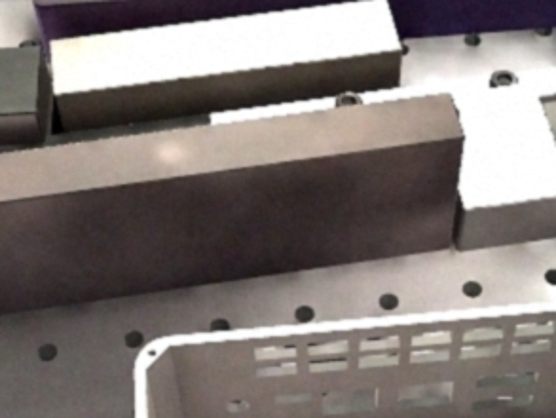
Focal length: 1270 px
depth of the long dark block seen at column 260, row 185
Measure in millimetres. Number only.
343
depth of the surface at column 287, row 257
Measure in millimetres. Number only.
371
depth of the surface at column 25, row 244
Measure in millimetres. Number only.
347
depth of the surface at column 230, row 365
Measure in millimetres. Number only.
306
